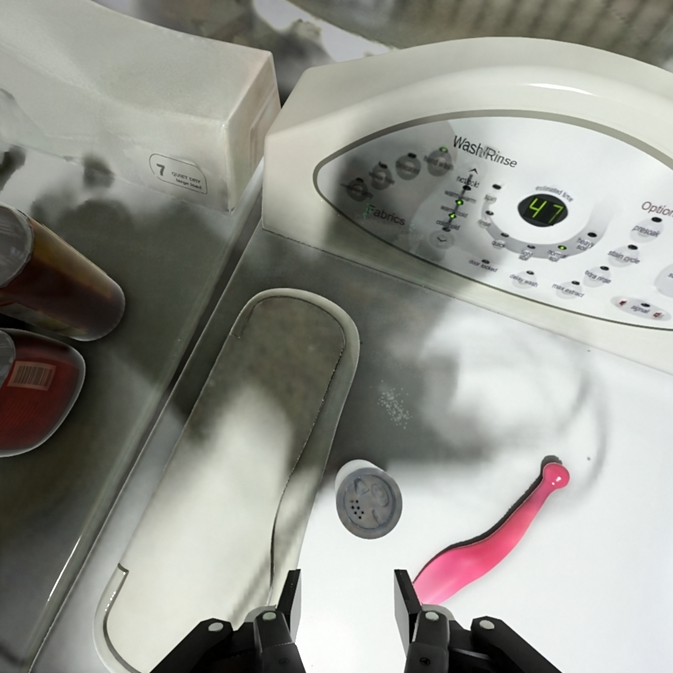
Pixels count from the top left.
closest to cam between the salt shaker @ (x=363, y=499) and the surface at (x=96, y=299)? the salt shaker @ (x=363, y=499)
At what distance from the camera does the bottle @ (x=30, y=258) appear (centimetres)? roughly 23.8 cm
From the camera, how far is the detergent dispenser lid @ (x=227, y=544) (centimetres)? roughly 28.1 cm
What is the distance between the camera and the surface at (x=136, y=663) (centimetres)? roughly 26.2 cm
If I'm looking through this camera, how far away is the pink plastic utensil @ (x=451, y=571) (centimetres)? roughly 28.5 cm
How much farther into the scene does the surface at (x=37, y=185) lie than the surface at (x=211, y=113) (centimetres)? roughly 7.1 cm
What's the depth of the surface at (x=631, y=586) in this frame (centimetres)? roughly 29.0 cm
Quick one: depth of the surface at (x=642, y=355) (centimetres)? roughly 32.9 cm
